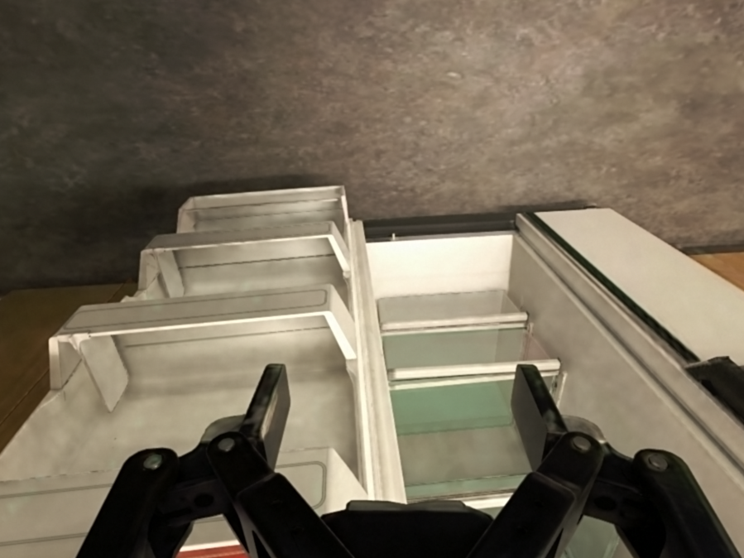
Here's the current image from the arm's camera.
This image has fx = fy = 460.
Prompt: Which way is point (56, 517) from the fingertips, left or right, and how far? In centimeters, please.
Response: Estimate: 28.2cm left.

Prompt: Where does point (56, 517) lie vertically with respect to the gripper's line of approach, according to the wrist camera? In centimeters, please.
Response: You need 22.9cm down.

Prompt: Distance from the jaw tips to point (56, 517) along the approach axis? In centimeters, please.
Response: Point (56, 517): 9.9cm.

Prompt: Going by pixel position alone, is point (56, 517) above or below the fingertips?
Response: Point (56, 517) appears below the fingertips in the 2D image.

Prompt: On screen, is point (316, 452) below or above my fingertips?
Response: Point (316, 452) appears below the fingertips in the image.

